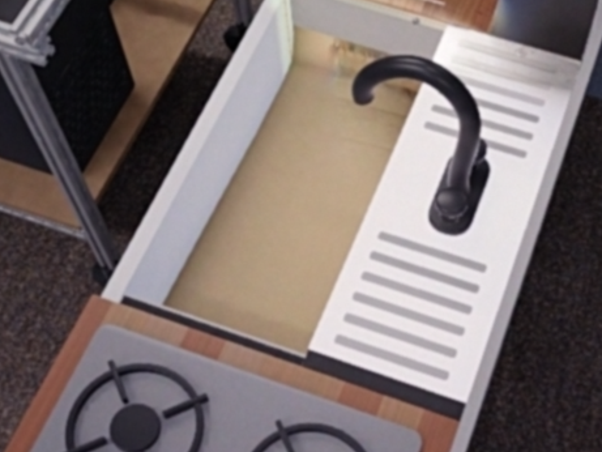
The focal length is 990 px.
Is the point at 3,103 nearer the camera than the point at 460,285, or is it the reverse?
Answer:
point at 460,285
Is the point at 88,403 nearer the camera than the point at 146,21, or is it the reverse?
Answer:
point at 88,403
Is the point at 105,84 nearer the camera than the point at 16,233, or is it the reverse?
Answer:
point at 105,84
